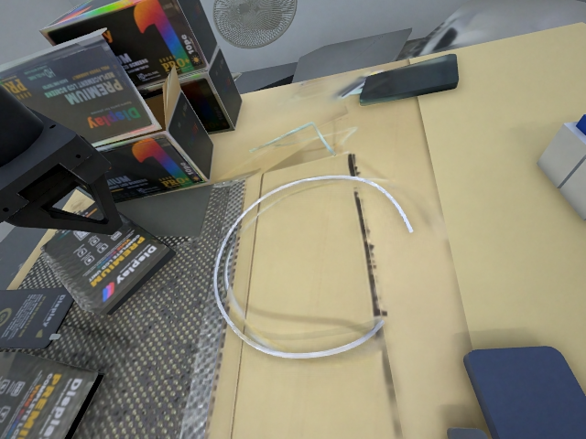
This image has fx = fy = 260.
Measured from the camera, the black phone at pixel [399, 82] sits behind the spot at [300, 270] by 0.141 metres.
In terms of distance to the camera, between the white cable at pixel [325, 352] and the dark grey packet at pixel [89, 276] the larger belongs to the dark grey packet.
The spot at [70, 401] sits 0.236 metres from the camera.
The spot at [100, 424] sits 0.228 metres from the camera.
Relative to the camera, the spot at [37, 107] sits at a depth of 0.295 metres.
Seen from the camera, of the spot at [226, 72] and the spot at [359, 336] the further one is the spot at [226, 72].
